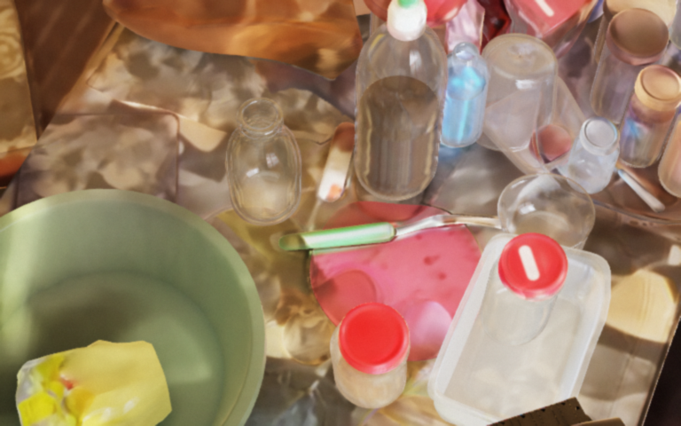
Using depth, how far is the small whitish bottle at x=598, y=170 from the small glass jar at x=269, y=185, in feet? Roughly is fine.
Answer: 1 ft
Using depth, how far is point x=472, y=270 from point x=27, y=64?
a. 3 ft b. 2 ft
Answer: b
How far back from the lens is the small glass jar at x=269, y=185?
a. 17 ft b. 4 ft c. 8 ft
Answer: b
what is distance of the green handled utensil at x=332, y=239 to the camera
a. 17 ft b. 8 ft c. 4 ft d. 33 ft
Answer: c
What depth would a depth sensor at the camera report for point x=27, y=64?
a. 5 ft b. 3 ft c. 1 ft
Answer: a
